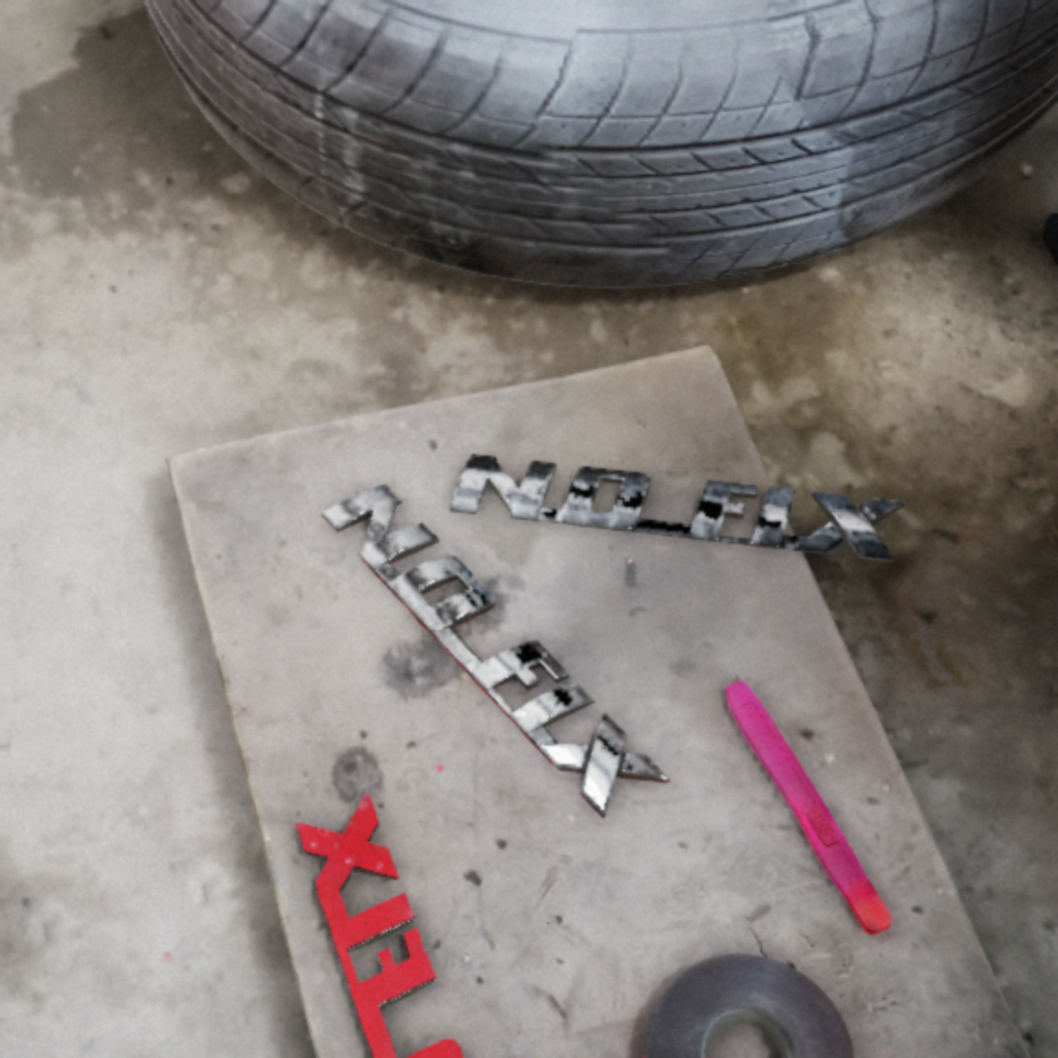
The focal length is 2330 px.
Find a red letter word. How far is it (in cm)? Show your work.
Pixel: (370, 996)
Edges: (334, 940), (413, 914)
Apparent span = sqrt((413 - 334)**2 + (940 - 914)**2) = 83 px
Real span ~ 3.7 cm
Depth = focal length * real span / apparent span = 2330 * 3.7 / 83 = 103.9 cm
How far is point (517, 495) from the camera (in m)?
1.162
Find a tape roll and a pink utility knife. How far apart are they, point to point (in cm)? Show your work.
Tape roll: pixel (794, 1031), depth ~ 97.9 cm
Pink utility knife: pixel (790, 785), depth ~ 105.8 cm
Difference in the image plane ~ 9.6 cm
Depth difference = 105.8 - 97.9 = 7.9 cm
Distance = sqrt(difference in the image plane**2 + depth difference**2) = sqrt(9.6**2 + 7.9**2) = 12.4 cm
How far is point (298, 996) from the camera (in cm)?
105.9
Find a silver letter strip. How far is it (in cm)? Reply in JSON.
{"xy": [344, 515], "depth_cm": 116.1}
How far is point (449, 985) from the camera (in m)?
1.015
